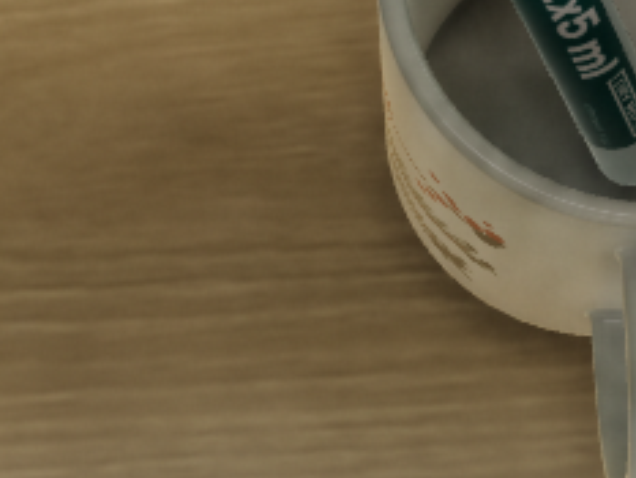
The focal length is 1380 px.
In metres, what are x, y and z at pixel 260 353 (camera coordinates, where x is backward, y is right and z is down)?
(-0.316, -0.013, 0.026)

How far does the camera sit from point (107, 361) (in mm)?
320

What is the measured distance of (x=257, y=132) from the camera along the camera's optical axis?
327 millimetres

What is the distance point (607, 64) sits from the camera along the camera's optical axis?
0.26m

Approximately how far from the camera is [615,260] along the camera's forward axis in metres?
0.23

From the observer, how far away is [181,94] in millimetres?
331

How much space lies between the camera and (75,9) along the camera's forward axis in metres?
0.34

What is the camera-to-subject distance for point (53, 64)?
33.6cm

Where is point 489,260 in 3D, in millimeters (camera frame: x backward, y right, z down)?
(-263, 33, 4)

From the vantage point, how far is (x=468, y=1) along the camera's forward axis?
1.051 feet

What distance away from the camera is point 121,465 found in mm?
315
